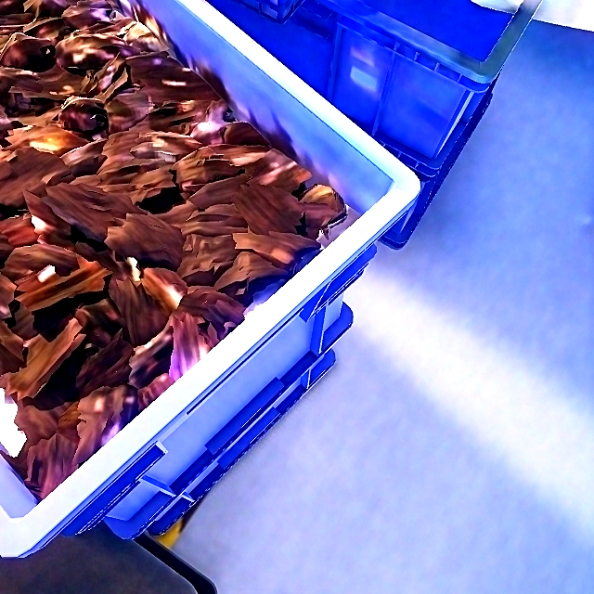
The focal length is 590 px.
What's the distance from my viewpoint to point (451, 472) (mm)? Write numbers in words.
nine hundred fifty-seven millimetres
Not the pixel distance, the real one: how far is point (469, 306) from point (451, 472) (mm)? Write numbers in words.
two hundred ninety-four millimetres
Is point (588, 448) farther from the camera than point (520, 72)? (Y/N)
N
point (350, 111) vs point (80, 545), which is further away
point (350, 111)
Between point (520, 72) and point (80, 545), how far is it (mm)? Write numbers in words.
one thousand two hundred five millimetres
